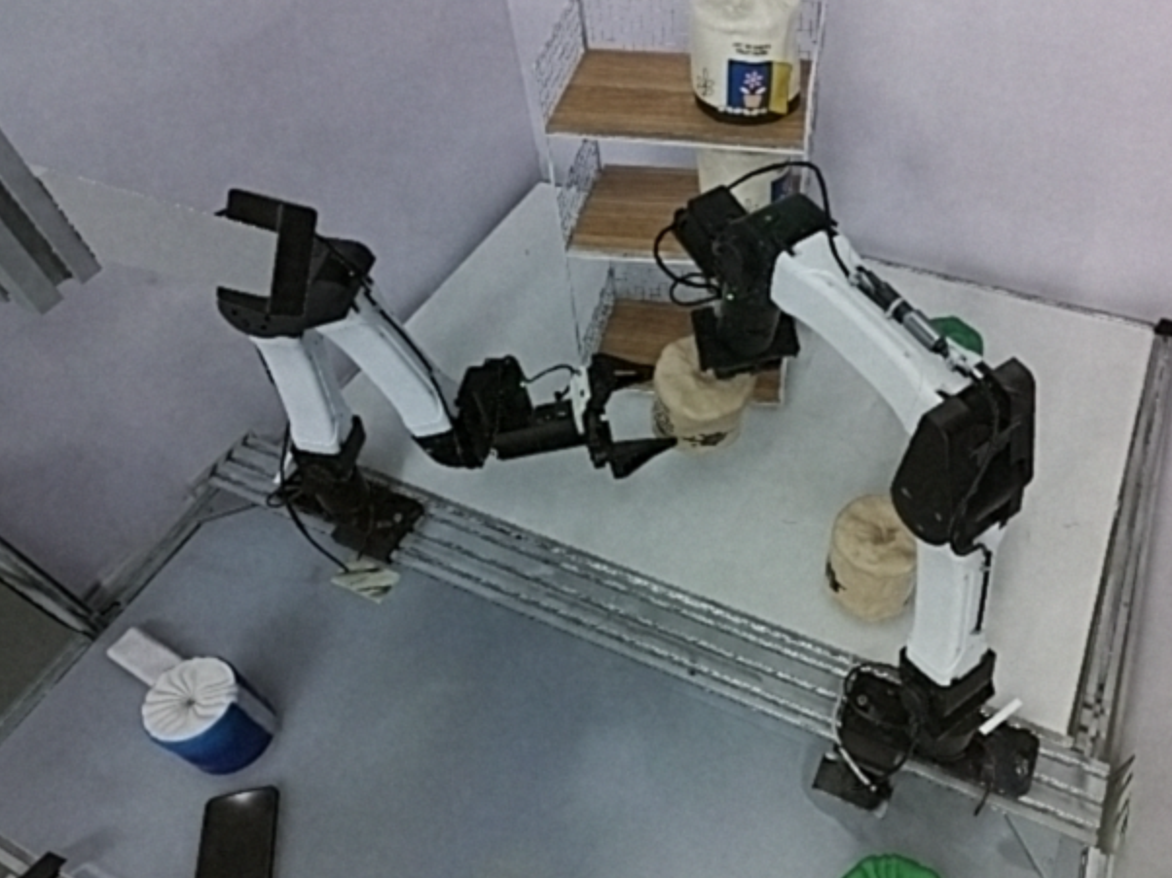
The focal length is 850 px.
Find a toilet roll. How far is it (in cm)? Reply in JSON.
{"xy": [219, 707], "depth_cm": 89.5}
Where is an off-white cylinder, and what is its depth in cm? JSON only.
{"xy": [729, 86], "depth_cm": 91.8}
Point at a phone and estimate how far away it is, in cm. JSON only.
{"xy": [250, 859], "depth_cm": 89.3}
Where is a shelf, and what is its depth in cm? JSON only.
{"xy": [651, 104], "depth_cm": 98.7}
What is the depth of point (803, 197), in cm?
70.0
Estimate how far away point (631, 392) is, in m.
1.29
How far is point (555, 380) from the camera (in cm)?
130.9
